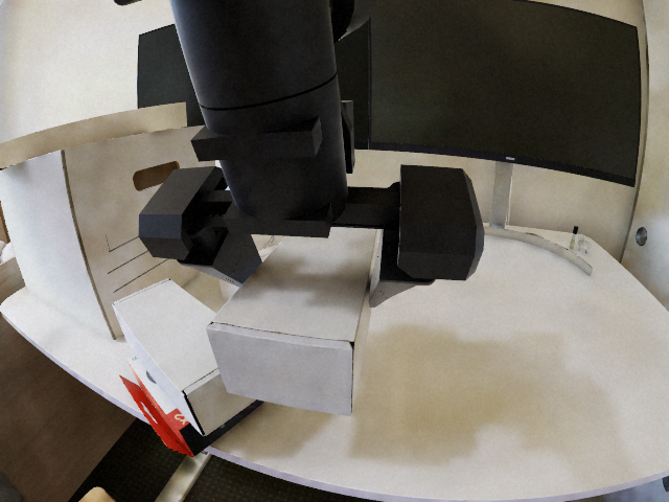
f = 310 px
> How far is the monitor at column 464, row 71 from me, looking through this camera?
52.1 centimeters
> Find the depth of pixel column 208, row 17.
6.9 centimeters
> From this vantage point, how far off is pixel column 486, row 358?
33.0 centimeters
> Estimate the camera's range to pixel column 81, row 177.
28.0 centimeters
